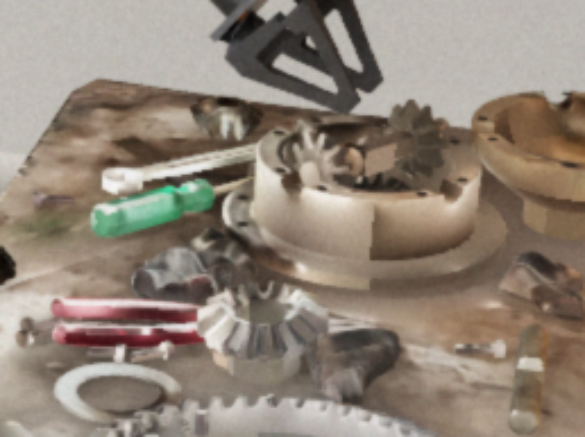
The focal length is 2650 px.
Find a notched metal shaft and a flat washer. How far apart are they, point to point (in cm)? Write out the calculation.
Notched metal shaft: pixel (529, 413), depth ≈ 172.3 cm
Flat washer: pixel (173, 392), depth ≈ 175.4 cm
Gap in the image plane ≈ 23.3 cm
Depth gap = 175.4 − 172.3 = 3.1 cm
Distance = √(gap in the image plane² + depth gap²) = √(23.3² + 3.1²) = 23.5 cm
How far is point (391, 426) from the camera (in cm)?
166.6
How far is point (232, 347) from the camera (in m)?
1.748
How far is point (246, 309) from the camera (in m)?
1.788
